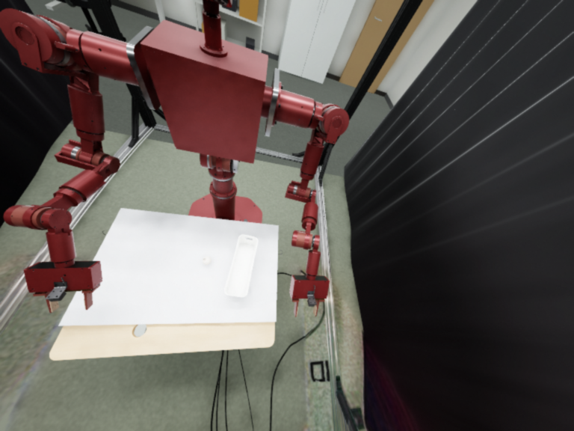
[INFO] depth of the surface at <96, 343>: 648 mm
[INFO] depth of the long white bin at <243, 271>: 880 mm
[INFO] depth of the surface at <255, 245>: 931 mm
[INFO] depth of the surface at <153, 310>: 721 mm
